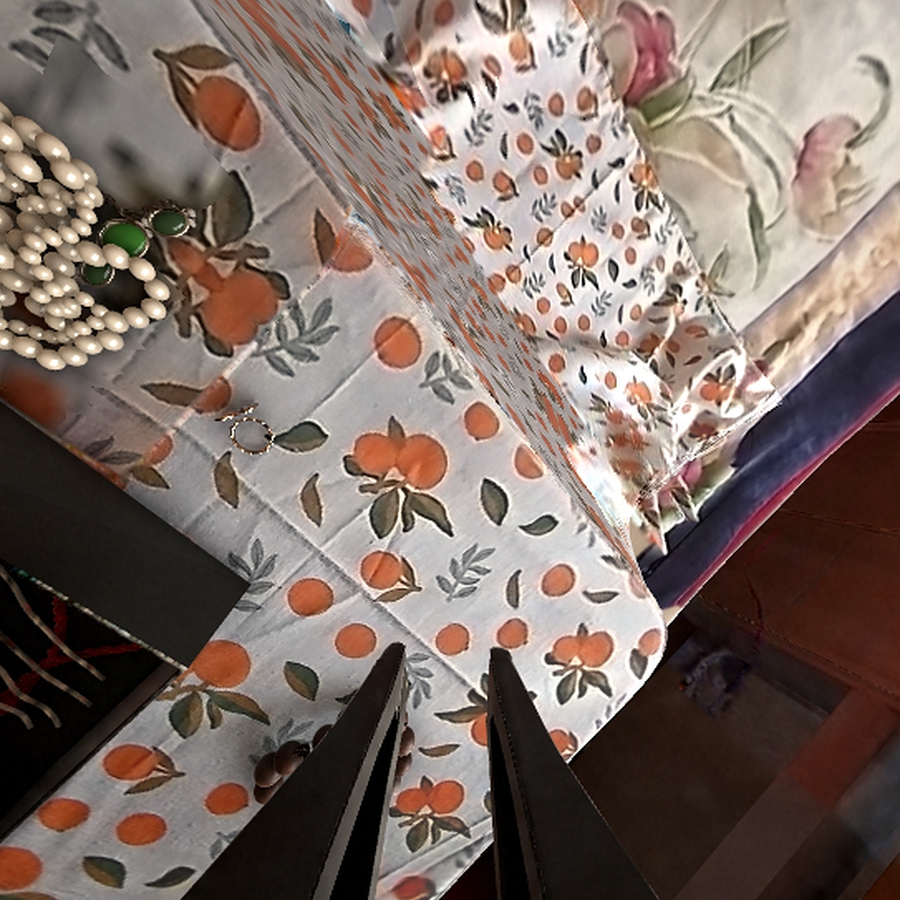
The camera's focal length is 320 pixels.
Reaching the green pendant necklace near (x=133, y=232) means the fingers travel 4.7 inches left, 4.6 inches up and 3.2 inches forward.
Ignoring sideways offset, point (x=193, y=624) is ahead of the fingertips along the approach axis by 0.7 inches.
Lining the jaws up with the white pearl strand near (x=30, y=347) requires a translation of 6.2 inches left and 3.1 inches up.
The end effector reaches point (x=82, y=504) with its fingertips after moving 5.3 inches left, 1.1 inches up and 1.4 inches forward.
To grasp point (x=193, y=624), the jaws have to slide left.
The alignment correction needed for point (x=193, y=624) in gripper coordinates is 3.7 inches left and 0.4 inches down.
